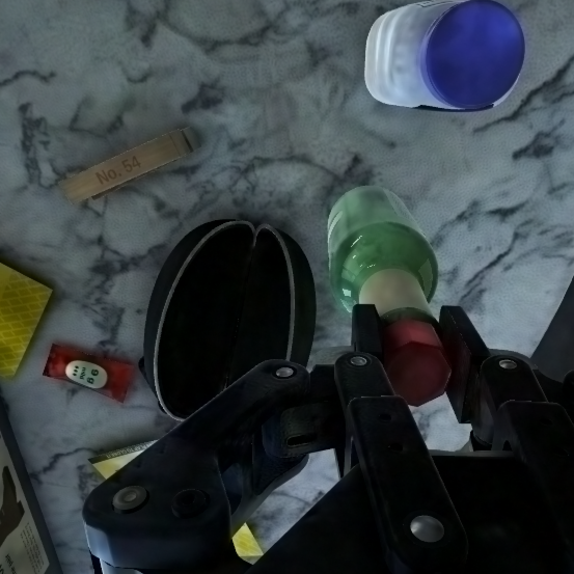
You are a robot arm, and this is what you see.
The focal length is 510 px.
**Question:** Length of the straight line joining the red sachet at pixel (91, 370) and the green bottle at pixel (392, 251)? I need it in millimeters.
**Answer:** 301 millimeters

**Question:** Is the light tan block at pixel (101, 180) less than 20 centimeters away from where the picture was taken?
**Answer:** nope

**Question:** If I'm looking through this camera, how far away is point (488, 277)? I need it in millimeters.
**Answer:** 377 millimeters

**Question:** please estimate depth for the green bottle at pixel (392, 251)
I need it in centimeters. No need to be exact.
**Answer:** 21 centimeters

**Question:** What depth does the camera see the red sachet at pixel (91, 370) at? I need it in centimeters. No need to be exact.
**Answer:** 42 centimeters

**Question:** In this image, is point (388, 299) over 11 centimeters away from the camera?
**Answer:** yep

